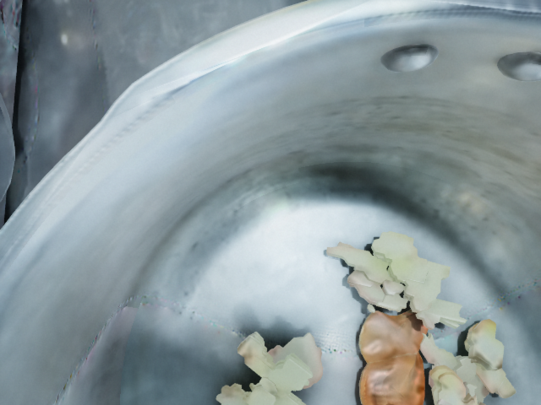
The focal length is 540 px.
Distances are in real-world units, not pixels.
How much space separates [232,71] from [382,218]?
0.183m

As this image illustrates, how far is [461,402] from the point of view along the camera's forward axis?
259mm

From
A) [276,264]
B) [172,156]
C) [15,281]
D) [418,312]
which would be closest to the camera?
[15,281]

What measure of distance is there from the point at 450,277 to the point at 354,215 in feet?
0.194

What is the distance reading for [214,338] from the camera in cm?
27.7

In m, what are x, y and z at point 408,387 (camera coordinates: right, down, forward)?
(0.068, 0.091, 0.265)

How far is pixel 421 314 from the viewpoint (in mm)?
261

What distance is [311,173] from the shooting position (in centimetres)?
28.0

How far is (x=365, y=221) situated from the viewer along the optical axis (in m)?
0.286

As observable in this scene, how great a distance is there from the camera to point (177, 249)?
27.2 centimetres

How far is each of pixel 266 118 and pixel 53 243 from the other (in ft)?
0.257

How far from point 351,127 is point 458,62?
80 millimetres

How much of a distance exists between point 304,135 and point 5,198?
0.160m

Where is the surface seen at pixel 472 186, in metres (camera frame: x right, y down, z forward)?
(0.101, -0.008, 0.272)

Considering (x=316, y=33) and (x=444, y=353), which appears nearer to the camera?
(x=316, y=33)

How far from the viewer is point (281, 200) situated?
0.284 metres

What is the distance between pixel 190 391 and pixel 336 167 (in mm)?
136

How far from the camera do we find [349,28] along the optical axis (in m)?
0.121

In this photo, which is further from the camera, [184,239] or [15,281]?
[184,239]

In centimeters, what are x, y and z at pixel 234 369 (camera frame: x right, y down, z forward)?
(-1.8, 8.5, 27.5)

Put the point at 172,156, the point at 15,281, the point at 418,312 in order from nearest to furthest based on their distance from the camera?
the point at 15,281, the point at 172,156, the point at 418,312

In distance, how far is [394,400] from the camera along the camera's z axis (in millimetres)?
258
